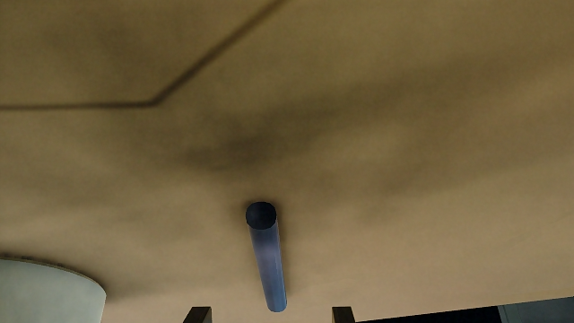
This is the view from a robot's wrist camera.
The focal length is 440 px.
Q: Distance from camera: which is greater, the dark cylindrical rod near (261, 228) or pixel (473, 74)?
A: the dark cylindrical rod near (261, 228)
Q: Find the real distance, not the image one, between the dark cylindrical rod near (261, 228) and pixel (318, 315).
A: approx. 150 mm
Q: Next, the distance between pixel (473, 74) and pixel (485, 77).
A: approx. 4 mm
Q: Which one's nearer, pixel (331, 186) or pixel (117, 87)?
A: pixel (117, 87)
